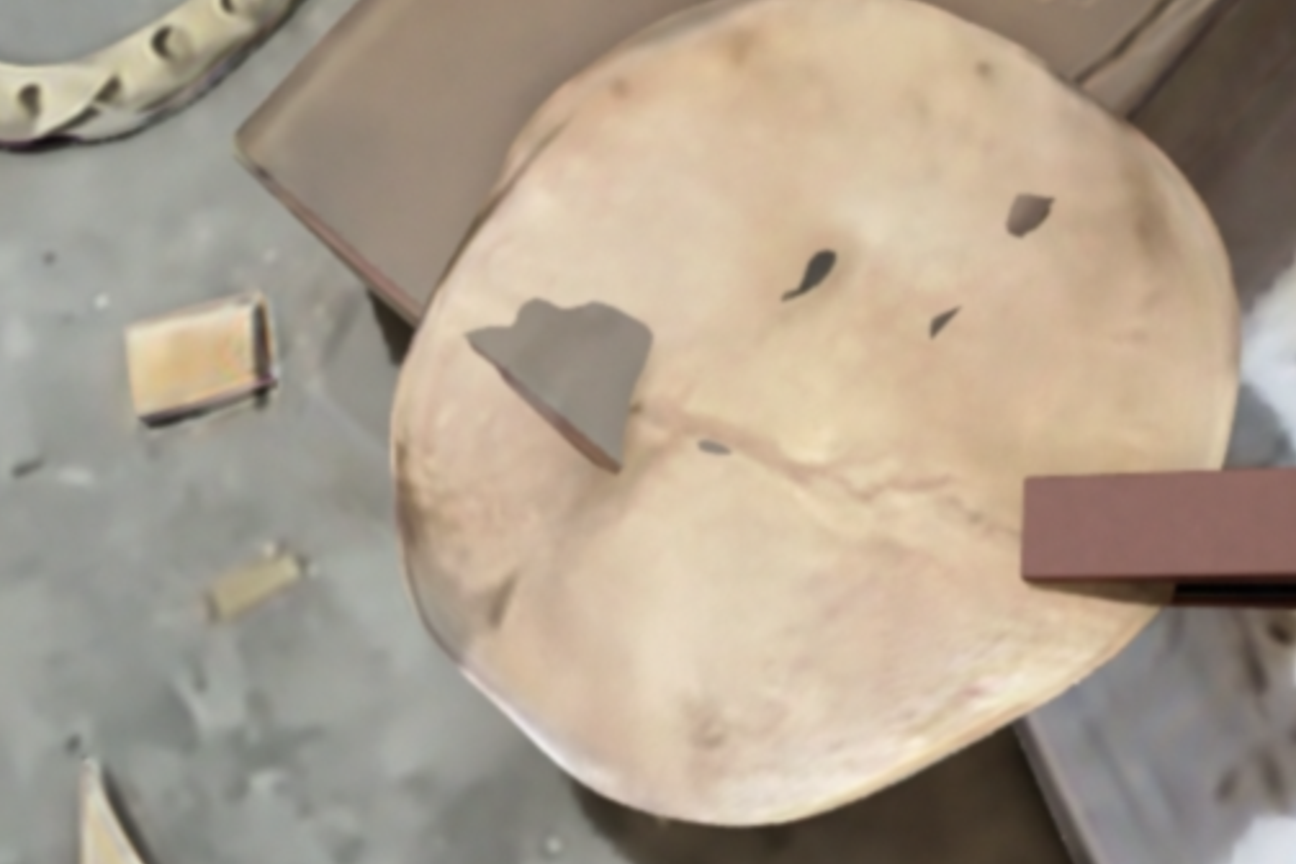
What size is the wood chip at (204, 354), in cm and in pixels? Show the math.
Real span ≈ 4.2 cm
Edge pixels: (128, 375), (269, 337)
Apparent span = √((269 - 128)² + (375 - 337)²) = 146 px
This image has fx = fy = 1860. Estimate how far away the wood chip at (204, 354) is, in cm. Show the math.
Distance from the camera = focal length · real span / apparent span = 1860 · 4.2 / 146 = 53.5 cm
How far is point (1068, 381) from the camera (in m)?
0.387
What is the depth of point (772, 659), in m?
0.378
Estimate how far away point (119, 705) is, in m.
0.512
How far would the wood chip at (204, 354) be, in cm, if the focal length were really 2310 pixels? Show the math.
Distance from the camera = focal length · real span / apparent span = 2310 · 4.2 / 146 = 66.5 cm
